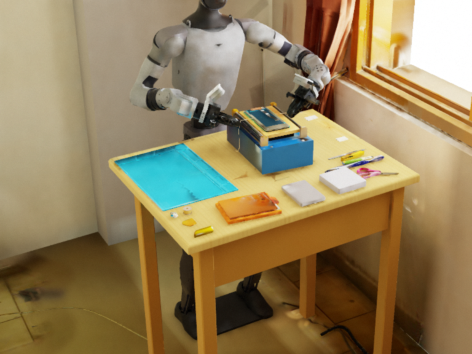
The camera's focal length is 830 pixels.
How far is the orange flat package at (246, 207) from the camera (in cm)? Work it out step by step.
Actual span ~ 16.5 cm
Edges: (220, 213), (278, 201)
Span in pixels = sqrt((278 - 220)**2 + (213 - 201)**2) = 59 px
Distance from the camera = focal length * actual span / span in pixels = 830 * 16.5 / 59 = 232.1 cm
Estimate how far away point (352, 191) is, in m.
2.277
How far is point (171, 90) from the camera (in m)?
2.426
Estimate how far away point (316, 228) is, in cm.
229.5
